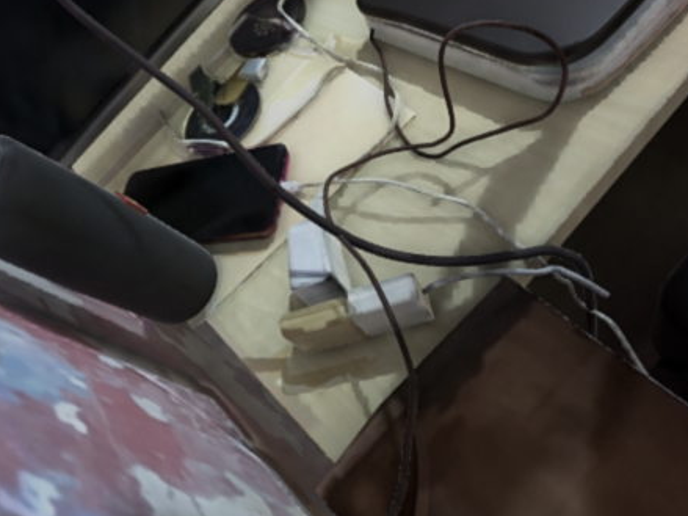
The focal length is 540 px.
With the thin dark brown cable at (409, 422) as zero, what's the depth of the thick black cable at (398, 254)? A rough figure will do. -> ~3 in
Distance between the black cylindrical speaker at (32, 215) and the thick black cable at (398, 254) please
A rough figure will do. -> ~8 in
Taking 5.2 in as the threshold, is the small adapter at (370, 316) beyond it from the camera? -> Yes
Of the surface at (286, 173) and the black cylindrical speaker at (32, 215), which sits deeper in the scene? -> The surface at (286, 173)
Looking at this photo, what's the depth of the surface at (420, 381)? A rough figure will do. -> ~11 in
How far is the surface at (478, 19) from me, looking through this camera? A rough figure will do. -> ~15 in
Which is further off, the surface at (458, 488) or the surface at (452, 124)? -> The surface at (452, 124)
